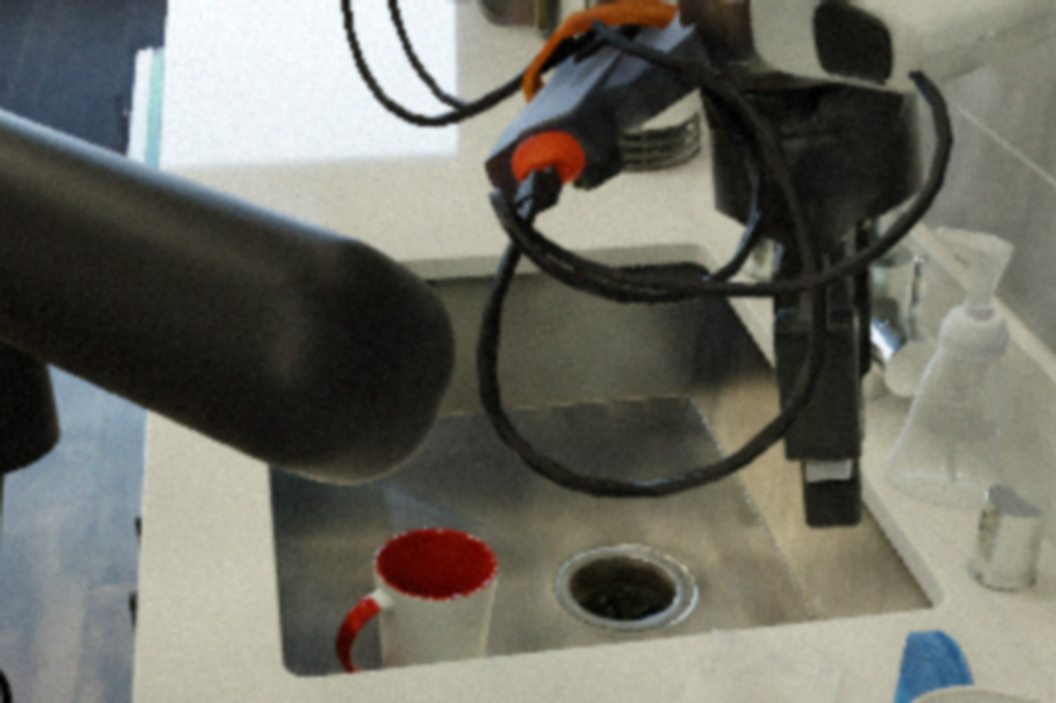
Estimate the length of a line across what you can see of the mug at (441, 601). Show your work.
Physical size ≈ 9.4 cm
Opposite edges: (359, 601), (494, 601)
Size in pixels = 494 − 359 = 135 px
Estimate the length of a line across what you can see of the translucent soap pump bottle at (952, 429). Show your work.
Physical size ≈ 6.2 cm
Opposite edges: (906, 420), (999, 439)
Size in pixels = √((999 − 906)² + (439 − 420)²) = 95 px
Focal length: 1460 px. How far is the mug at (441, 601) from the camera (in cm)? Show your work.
Depth = focal length × physical size / size in pixels = 1460 × 9.4 / 135 = 101.7 cm
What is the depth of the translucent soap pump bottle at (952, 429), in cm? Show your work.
Depth = focal length × physical size / size in pixels = 1460 × 6.2 / 95 = 95.3 cm
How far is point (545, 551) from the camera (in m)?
1.248
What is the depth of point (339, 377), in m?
0.173
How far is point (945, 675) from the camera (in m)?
0.736
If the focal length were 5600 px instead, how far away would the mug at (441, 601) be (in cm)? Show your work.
Depth = focal length × physical size / size in pixels = 5600 × 9.4 / 135 = 389.9 cm
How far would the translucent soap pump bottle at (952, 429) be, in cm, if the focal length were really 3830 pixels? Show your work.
Depth = focal length × physical size / size in pixels = 3830 × 6.2 / 95 = 250.0 cm
